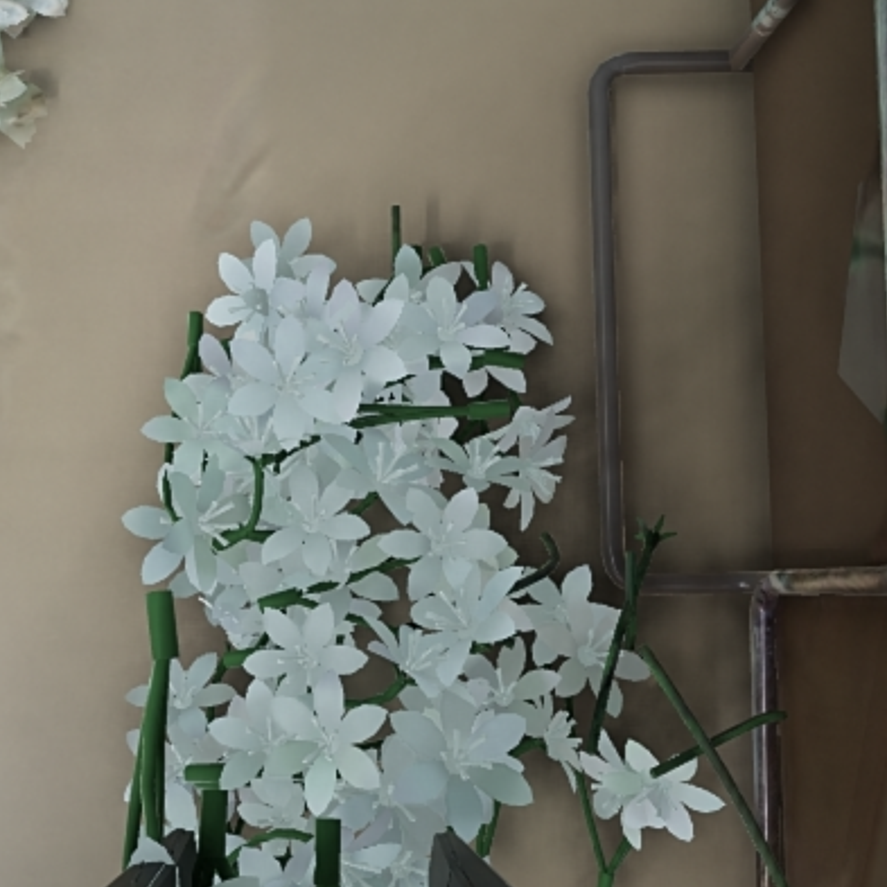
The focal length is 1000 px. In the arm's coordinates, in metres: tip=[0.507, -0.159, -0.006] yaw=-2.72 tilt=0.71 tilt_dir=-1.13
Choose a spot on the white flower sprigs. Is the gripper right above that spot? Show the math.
White flower sprigs: pixel (648, 795)
Going straight down, the gripper lands at: (322, 749)
Offset right in the picture ≈ 0.078 m
Offset up in the picture ≈ -0.015 m
Picture right, in the arm's axes = (cos(yaw), sin(yaw)) = (cos(-2.72), sin(-2.72)) = (-0.912, -0.409)
Picture up, in the arm's axes = (-sin(yaw), cos(yaw)) = (0.409, -0.912)
Move = offset right × picture right + offset up × picture up = 0.078 × (-0.912, -0.409) + (-0.015) × (0.409, -0.912) = (-0.077, -0.018) m
Goal = tip + move = (0.507, -0.159) + (-0.077, -0.018) = (0.430, -0.177) m
Distance to move = √((-0.077)² + (-0.018)²) = 0.079 m
Lined up (within 0.02 m)? 0.079 ≥ 0.02, so no
